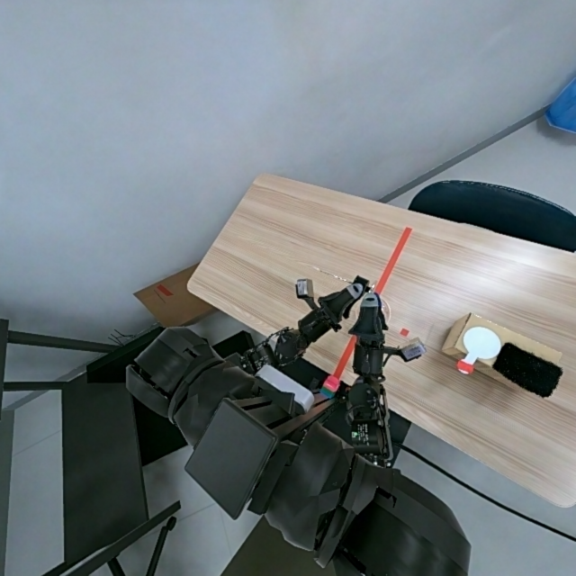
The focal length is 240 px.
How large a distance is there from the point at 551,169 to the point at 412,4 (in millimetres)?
1372

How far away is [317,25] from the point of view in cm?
73.3

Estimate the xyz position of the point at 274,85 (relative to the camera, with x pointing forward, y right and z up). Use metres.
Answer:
(0.817, -0.044, 0.679)

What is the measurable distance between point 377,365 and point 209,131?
0.911 m

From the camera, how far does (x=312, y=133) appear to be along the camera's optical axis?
102.2cm

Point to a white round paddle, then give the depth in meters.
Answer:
(483, 339), 0.559 meters

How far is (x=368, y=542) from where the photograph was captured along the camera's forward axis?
19.3 cm

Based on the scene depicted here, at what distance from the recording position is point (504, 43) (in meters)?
1.046

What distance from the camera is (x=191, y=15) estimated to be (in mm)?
614

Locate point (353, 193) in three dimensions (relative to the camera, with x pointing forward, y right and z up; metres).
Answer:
(1.454, 0.389, 0.566)

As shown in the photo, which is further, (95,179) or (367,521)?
(95,179)

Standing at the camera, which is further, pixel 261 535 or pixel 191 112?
pixel 261 535

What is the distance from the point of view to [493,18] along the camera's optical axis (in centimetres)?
93.7

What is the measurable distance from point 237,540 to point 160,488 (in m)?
0.534

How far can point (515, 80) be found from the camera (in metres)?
1.247

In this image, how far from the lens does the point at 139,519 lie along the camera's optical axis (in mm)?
1199

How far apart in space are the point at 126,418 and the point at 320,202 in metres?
1.576

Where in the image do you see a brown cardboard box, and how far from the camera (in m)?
(453,349), 0.590 m

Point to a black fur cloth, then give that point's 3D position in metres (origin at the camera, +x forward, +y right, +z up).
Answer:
(517, 370), at (0.522, 0.490, -0.176)
